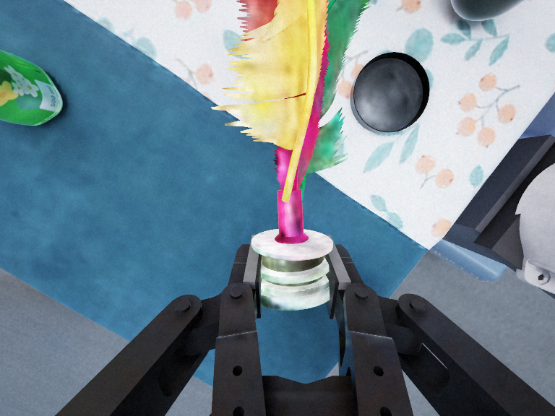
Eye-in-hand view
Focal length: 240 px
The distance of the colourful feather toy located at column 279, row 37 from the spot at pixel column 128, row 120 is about 28 centimetres.
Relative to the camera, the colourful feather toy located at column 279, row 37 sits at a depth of 8 centimetres.
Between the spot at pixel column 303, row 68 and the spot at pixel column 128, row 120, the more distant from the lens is the spot at pixel column 128, row 120.
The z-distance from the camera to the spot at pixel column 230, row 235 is 30 centimetres.
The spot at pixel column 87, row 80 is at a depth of 28 centimetres.
